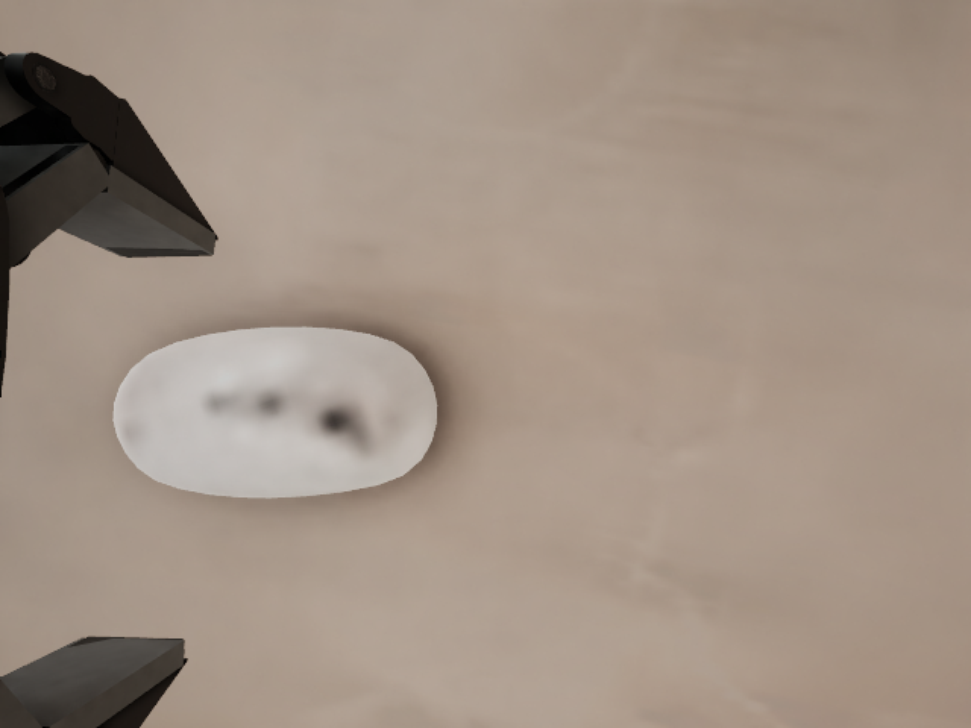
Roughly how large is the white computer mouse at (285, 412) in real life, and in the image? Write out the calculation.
Physical size ≈ 11.1 cm
Edges: (114, 412), (436, 412)
Size in the image = 436 − 114 = 322 px
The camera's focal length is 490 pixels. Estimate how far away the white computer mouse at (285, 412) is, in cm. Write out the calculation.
Distance from the camera = focal length × physical size ÷ size in the image = 490 × 11.1 ÷ 322 = 16.9 cm
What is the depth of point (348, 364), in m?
0.163
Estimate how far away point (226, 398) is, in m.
0.160
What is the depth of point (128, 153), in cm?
10.6
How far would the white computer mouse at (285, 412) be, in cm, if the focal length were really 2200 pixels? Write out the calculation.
Distance from the camera = focal length × physical size ÷ size in the image = 2200 × 11.1 ÷ 322 = 75.8 cm
